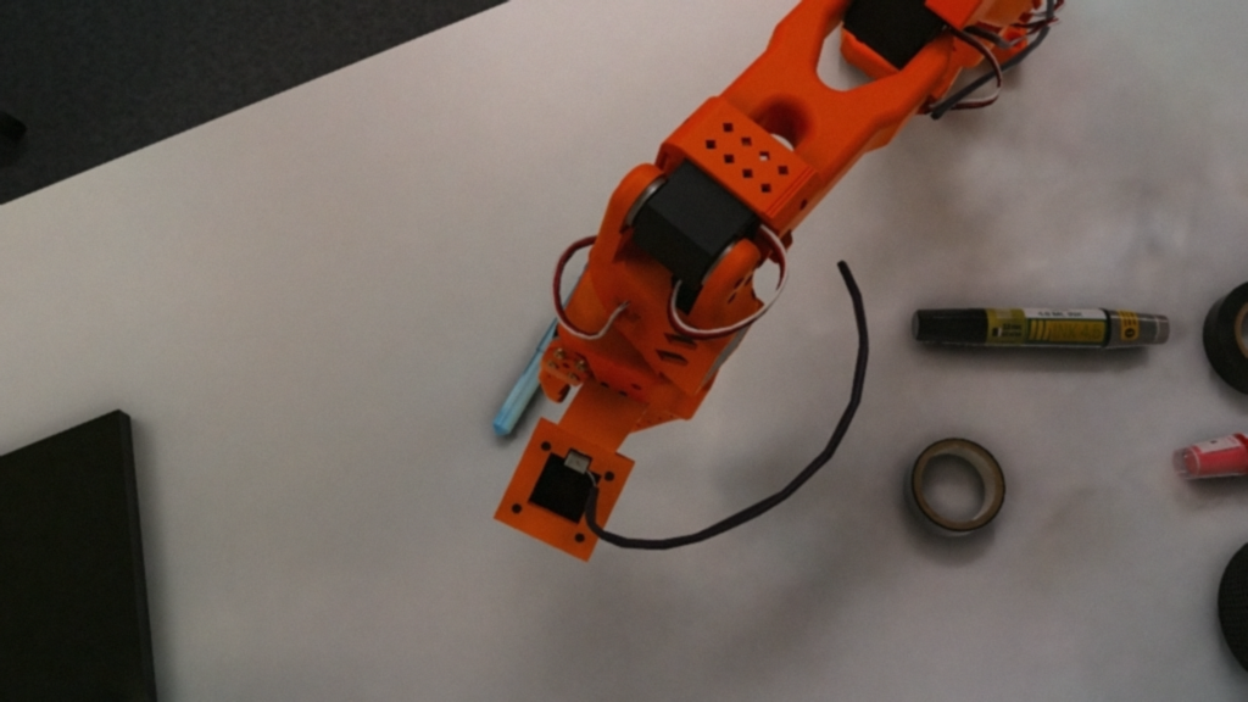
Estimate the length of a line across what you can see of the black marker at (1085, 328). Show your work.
Actual size ≈ 9.7 cm
Opposite edges: (983, 328), (1169, 328)
Size in pixels = 1169 − 983 = 186 px
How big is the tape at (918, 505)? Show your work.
Actual size ≈ 5.0 cm
Opposite edges: (909, 509), (999, 464)
Size in pixels = √((999 − 909)² + (509 − 464)²) = 101 px
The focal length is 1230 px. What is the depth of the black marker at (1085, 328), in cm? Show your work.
Distance from the camera = focal length × actual size / size in pixels = 1230 × 9.7 / 186 = 64.1 cm
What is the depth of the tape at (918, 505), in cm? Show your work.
Distance from the camera = focal length × actual size / size in pixels = 1230 × 5.0 / 101 = 60.9 cm
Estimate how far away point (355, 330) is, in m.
0.642
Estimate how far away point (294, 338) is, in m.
0.640
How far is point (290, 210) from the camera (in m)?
0.658
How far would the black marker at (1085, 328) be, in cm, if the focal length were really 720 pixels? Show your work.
Distance from the camera = focal length × actual size / size in pixels = 720 × 9.7 / 186 = 37.5 cm
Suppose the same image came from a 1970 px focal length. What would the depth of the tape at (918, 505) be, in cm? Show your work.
Distance from the camera = focal length × actual size / size in pixels = 1970 × 5.0 / 101 = 97.5 cm
